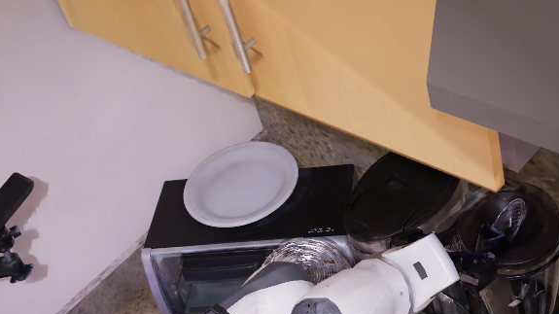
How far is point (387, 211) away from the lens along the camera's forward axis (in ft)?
4.75

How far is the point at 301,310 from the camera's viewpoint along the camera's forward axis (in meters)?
1.02

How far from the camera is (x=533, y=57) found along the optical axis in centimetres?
73.6

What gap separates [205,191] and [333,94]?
64.0 cm

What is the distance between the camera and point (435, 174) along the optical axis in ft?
4.82

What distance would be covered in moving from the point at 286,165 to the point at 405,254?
0.66m

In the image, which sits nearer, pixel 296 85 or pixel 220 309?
pixel 220 309

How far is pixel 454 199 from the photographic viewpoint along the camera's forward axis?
4.763ft

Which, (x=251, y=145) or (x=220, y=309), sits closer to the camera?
(x=220, y=309)

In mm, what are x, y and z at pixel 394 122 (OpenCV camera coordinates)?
(138, -42, 1110)

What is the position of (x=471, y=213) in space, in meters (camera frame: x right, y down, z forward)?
(0.281, 0.083, 1.352)

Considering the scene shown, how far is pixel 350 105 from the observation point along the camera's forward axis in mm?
1154

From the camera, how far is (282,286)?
111.4 centimetres

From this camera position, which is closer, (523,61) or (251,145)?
(523,61)

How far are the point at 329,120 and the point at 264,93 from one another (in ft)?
0.40

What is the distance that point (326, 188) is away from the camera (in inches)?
66.21

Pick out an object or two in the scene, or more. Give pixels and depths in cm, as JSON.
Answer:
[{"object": "round wire utensil", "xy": [342, 255], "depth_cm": 145.8}, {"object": "white plate", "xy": [258, 186], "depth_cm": 172.6}]

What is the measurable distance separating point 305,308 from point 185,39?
487mm
